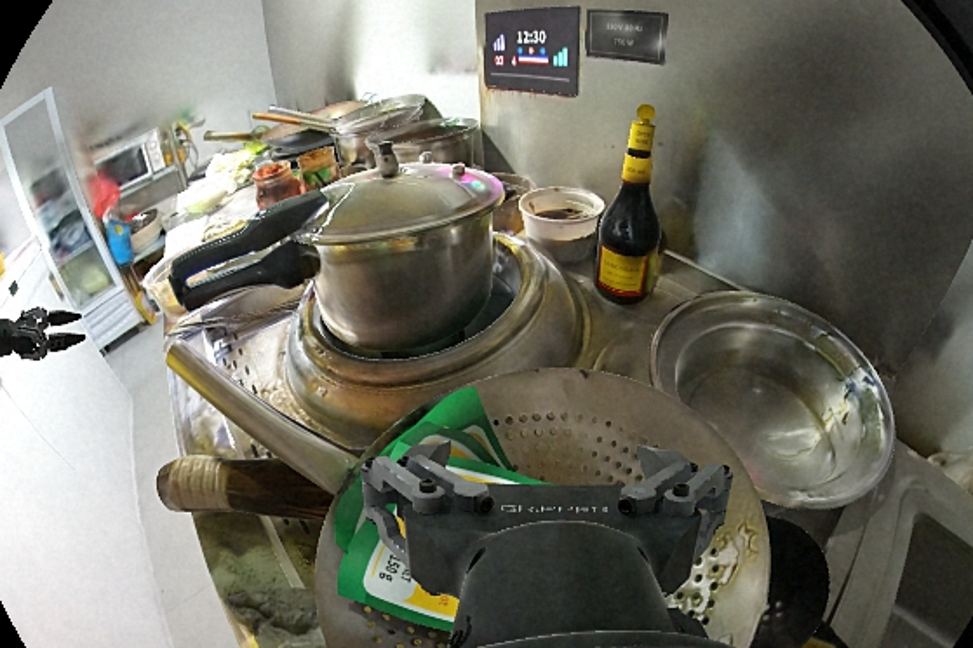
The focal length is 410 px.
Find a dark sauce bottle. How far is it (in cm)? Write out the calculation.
Pixel: (620, 223)
Opposite edges: (600, 221), (661, 232)
Apparent size = √((661 - 600)² + (232 - 221)²) = 62 px
Physical size ≈ 8.5 cm
Depth = focal length × physical size / apparent size = 410 × 8.5 / 62 = 56.2 cm
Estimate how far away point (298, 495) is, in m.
0.299
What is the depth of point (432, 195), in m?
0.395
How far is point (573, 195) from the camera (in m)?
0.718
